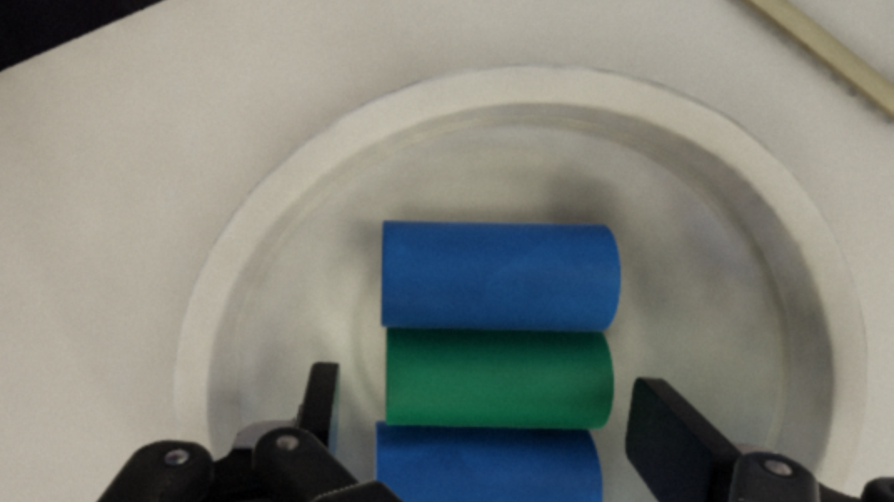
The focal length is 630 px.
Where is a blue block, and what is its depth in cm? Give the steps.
Pixel: (506, 276)
Endpoints: (382, 273), (620, 278)
Apparent span = sqrt((620 - 382)^2 + (278 - 273)^2) = 238 px
Actual span ≈ 6.0 cm
Distance from the camera = focal length * actual span / apparent span = 630 * 6.0 / 238 = 15.9 cm
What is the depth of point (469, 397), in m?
0.17
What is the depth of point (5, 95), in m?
0.19
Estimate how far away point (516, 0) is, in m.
0.18
